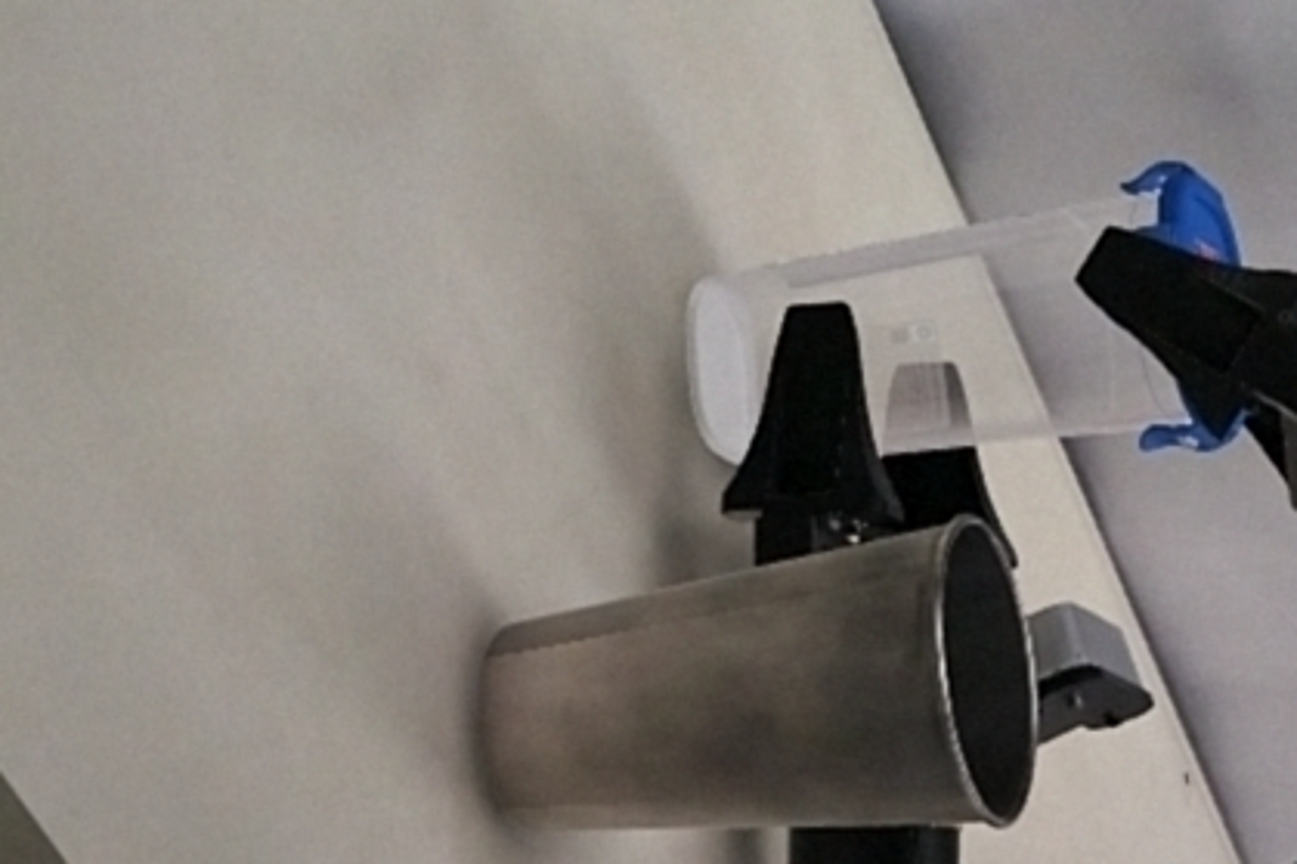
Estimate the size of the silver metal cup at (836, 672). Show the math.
Physical size: about 16.1 cm
Edges: (480, 675), (1033, 671)
Size in pixels = sqrt((1033 - 480)^2 + (675 - 671)^2) = 553 px
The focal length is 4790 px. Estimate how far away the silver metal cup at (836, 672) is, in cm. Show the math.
Depth = focal length * physical size / size in pixels = 4790 * 16.1 / 553 = 139.5 cm
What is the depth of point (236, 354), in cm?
125.2
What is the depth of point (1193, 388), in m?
1.471
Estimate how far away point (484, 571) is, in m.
1.395
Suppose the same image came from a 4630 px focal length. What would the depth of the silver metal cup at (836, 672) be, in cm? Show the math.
Depth = focal length * physical size / size in pixels = 4630 * 16.1 / 553 = 134.8 cm
